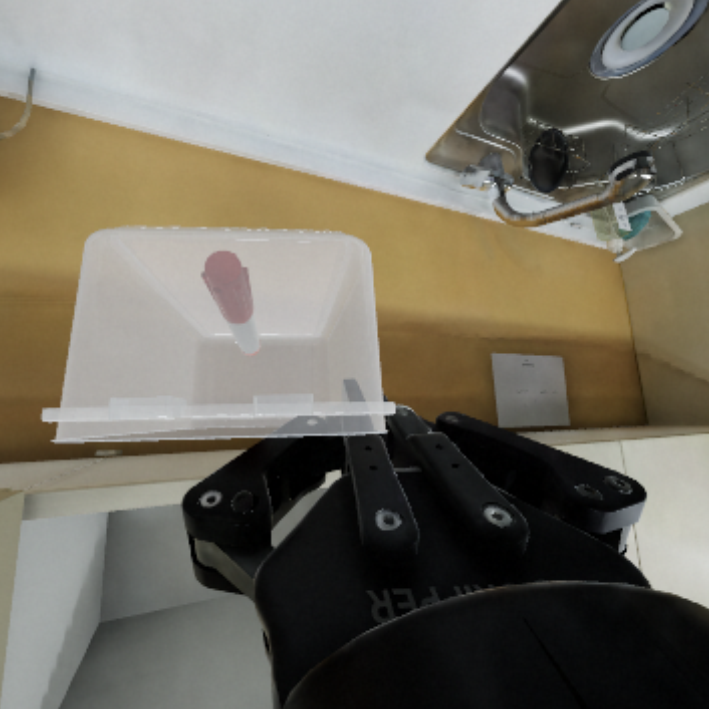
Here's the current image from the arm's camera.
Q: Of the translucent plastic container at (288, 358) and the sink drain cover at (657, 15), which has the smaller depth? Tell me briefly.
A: Looks like the translucent plastic container.
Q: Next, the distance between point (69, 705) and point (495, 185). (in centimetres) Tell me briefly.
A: Around 119.4 centimeters, point to point.
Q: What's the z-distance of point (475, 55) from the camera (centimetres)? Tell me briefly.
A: Roughly 59.8 centimeters from the viewpoint.
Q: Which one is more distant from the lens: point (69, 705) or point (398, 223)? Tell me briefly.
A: Point (398, 223), I'd say.
